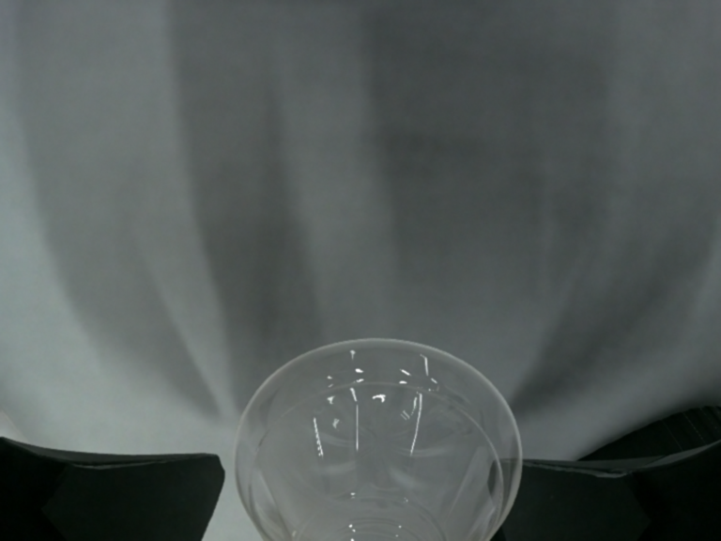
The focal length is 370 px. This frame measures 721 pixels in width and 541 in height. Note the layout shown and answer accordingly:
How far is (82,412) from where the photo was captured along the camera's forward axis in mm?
127

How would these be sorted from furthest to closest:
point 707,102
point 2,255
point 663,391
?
point 663,391 > point 2,255 > point 707,102

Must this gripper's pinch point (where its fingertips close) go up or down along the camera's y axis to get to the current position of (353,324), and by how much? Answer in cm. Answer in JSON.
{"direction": "up", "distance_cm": 4.0}

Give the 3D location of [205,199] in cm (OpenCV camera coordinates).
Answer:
(-3.7, -1.7, 8.1)

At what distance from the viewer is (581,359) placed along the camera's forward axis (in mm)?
101

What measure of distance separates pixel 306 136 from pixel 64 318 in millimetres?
107

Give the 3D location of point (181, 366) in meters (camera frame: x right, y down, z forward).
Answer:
(-0.057, 0.031, 0.107)

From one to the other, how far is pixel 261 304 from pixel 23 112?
3.67 inches

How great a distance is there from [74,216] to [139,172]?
29mm

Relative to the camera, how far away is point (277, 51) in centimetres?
6.5

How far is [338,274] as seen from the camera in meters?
0.089

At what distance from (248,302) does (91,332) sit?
0.214 ft

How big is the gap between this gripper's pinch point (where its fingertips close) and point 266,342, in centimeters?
4.2

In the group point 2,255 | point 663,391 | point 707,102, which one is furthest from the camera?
point 663,391

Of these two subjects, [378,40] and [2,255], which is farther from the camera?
[2,255]

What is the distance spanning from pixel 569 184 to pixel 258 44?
2.98 inches

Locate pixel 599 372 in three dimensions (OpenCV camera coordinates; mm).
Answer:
(81, 34, 104)

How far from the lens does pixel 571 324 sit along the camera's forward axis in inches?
3.73

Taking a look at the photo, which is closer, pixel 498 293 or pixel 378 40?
pixel 378 40

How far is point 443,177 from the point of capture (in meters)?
0.077

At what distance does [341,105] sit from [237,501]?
176mm

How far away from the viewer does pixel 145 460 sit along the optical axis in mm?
65

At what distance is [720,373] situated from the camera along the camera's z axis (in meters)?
0.108

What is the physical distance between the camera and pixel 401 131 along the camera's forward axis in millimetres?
73

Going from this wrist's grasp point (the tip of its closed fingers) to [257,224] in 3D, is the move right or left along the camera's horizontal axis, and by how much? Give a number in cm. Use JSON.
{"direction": "left", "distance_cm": 2.2}

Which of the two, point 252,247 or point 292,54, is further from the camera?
point 252,247

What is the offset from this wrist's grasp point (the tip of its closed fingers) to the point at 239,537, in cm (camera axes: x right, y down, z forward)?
(-7.2, 11.0, 8.0)
